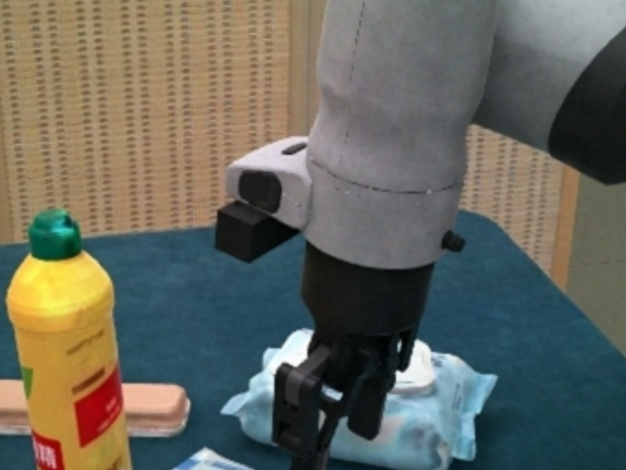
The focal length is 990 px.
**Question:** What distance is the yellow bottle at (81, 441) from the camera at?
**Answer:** 60.4 cm

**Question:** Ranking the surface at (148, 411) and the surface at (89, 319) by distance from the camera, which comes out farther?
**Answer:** The surface at (148, 411)

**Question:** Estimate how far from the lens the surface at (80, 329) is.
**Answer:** 57.9 cm

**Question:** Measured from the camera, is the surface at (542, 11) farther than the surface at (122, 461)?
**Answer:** No

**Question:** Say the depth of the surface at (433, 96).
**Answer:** 48.0 cm

